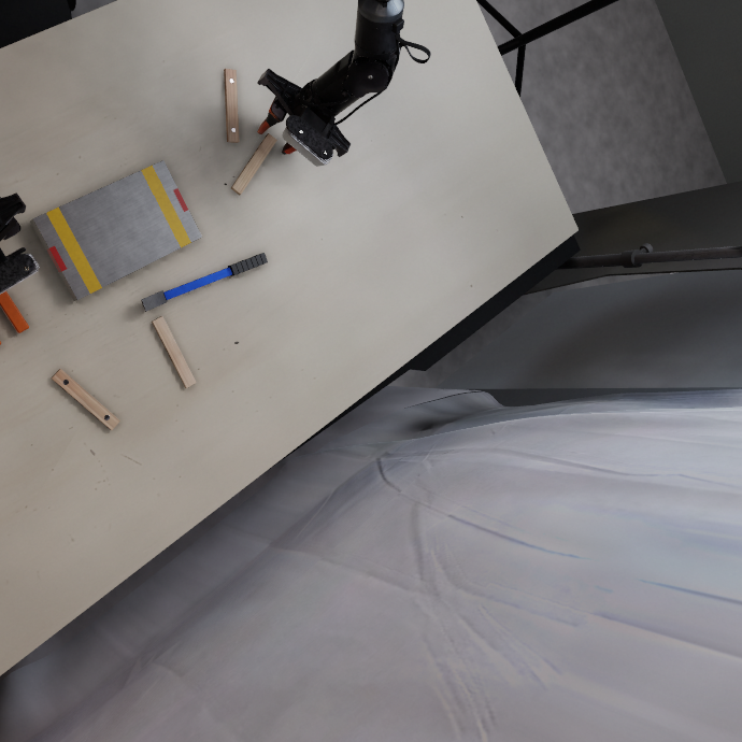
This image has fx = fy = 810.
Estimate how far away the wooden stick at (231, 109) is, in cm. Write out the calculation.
Real span: about 11.1 cm
Edge pixels: (229, 68), (233, 142)
Apparent span = sqrt((233 - 229)^2 + (142 - 68)^2) = 74 px
Distance from the camera = focal length * real span / apparent span = 810 * 11.1 / 74 = 121.5 cm
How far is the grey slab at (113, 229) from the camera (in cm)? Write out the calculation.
Real span: about 20.2 cm
Edge pixels: (52, 260), (181, 196)
Apparent span = sqrt((181 - 52)^2 + (260 - 196)^2) = 144 px
Distance from the camera = focal length * real span / apparent span = 810 * 20.2 / 144 = 113.6 cm
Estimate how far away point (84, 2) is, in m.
1.862
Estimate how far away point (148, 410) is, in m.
1.152
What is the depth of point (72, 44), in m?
1.112
